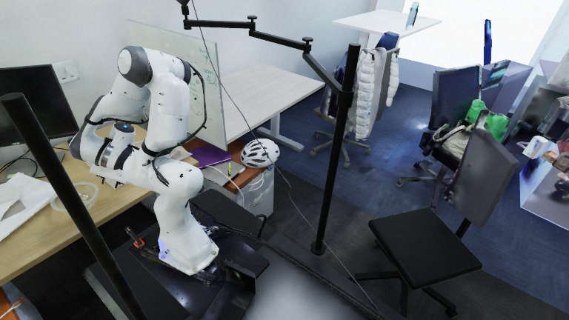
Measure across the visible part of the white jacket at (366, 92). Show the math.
True size ≈ 71.2 cm
Edges: (357, 140), (375, 48)
Apparent size = √((375 − 357)² + (140 − 48)²) = 94 px
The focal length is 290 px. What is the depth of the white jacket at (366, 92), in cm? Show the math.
Distance = focal length × true size ÷ apparent size = 290 × 71.2 ÷ 94 = 219.7 cm
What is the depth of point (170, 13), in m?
1.964
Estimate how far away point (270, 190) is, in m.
2.047
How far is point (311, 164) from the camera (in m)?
2.774
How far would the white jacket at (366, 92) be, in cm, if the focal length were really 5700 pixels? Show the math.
Distance = focal length × true size ÷ apparent size = 5700 × 71.2 ÷ 94 = 4317.4 cm
